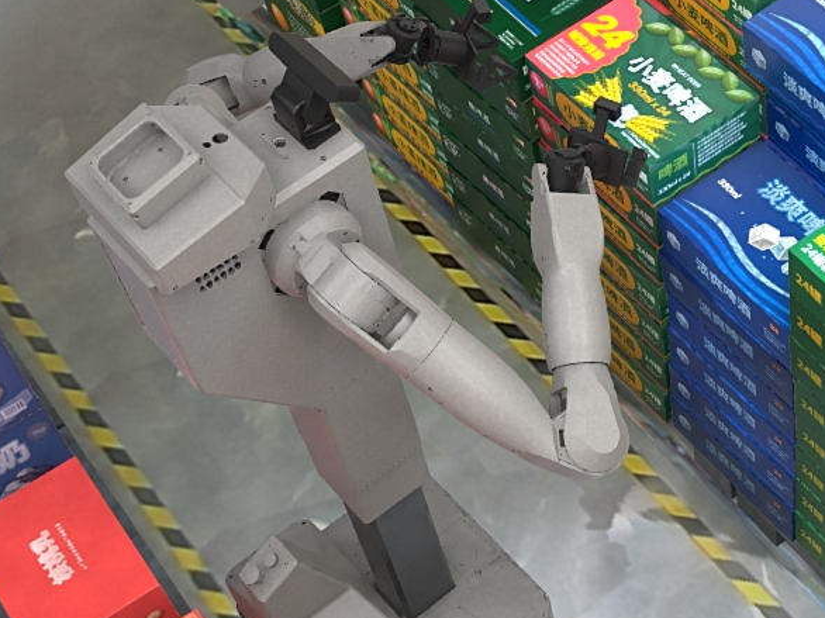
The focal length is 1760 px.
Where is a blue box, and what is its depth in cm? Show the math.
Location: (756, 196)
Edges: (715, 299), (820, 191)
Apparent size = sqrt((820 - 715)^2 + (299 - 191)^2) = 151 px
Physical size: about 29.2 cm
Depth = focal length * physical size / apparent size = 1760 * 29.2 / 151 = 340.3 cm
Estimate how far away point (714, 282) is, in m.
3.404
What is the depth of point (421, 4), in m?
3.799
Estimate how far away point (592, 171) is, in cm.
285.1
